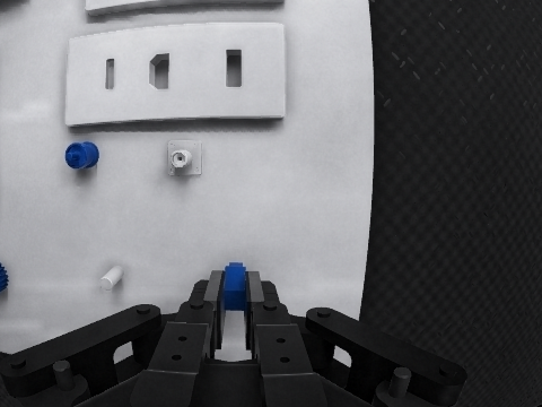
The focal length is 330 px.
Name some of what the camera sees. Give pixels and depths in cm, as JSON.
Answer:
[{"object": "blue stepped cylinder", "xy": [86, 152], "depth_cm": 14.7}]

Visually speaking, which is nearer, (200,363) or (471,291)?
(200,363)

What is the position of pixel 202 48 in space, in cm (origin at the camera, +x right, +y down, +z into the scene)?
(-3.3, -7.7, 15.1)

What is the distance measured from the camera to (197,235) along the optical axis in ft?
0.57

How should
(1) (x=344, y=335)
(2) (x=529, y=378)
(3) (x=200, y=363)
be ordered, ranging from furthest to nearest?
(2) (x=529, y=378) > (1) (x=344, y=335) > (3) (x=200, y=363)

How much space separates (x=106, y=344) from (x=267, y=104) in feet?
0.41

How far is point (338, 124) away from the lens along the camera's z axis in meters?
0.17

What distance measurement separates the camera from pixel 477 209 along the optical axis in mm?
194

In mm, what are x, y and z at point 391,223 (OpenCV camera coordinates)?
(72, 11, 189)

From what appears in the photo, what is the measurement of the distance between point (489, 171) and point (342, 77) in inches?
4.70

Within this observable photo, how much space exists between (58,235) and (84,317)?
54mm

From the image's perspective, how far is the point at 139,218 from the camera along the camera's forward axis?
17.0 cm

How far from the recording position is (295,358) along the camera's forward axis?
7.5 cm

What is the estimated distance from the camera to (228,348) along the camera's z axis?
0.613ft

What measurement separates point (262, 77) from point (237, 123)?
0.03m

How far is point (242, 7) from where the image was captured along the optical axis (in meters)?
0.16

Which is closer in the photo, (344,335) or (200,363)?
(200,363)

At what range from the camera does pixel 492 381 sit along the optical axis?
22.3 centimetres
